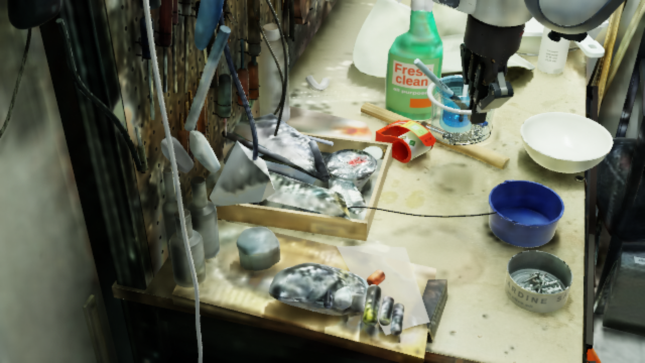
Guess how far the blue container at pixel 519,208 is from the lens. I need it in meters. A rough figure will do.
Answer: About 1.16 meters.
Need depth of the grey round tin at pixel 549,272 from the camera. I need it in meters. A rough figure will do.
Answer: About 1.05 meters.
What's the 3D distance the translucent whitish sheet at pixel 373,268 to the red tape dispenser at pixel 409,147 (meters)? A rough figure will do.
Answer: About 0.28 meters.
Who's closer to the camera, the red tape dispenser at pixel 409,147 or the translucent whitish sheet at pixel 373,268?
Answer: The translucent whitish sheet.
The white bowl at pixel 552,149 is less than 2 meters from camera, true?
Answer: Yep.
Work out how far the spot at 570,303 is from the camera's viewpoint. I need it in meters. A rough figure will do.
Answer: About 1.01 meters.
